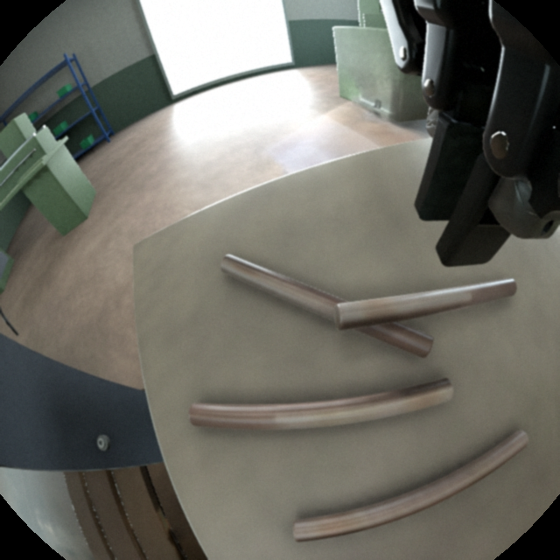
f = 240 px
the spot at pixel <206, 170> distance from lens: 61.6 inches.
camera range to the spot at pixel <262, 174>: 55.6 inches.
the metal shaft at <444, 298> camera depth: 3.9 inches.
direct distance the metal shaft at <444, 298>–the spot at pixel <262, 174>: 58.4 inches.
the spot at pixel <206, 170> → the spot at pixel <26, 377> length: 66.9 inches.
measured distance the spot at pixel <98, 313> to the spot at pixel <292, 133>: 72.6 inches.
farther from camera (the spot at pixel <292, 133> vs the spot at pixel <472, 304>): The spot at pixel <292, 133>.
